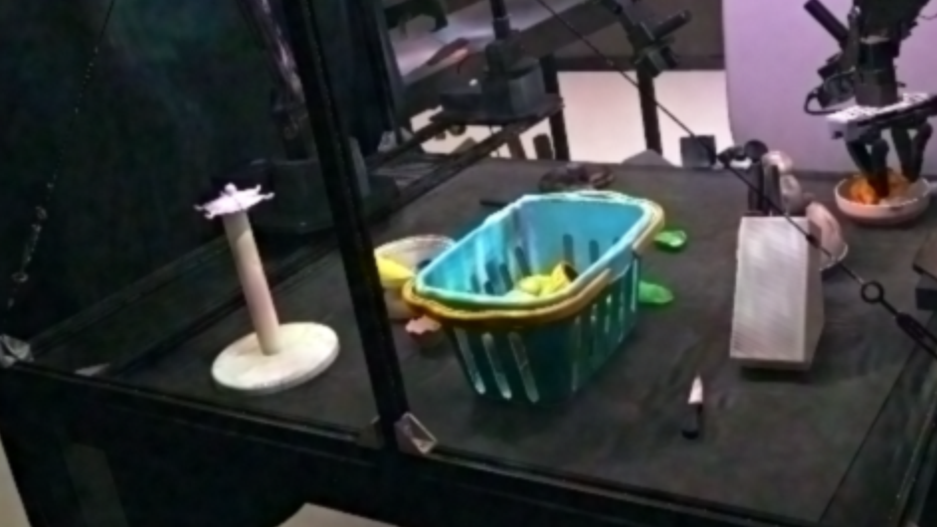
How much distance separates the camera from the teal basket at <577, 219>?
~1164 mm.
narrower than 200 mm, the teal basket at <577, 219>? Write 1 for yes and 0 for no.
0
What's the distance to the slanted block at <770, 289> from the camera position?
~1006 mm.
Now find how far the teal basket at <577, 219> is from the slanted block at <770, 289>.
~248 mm.
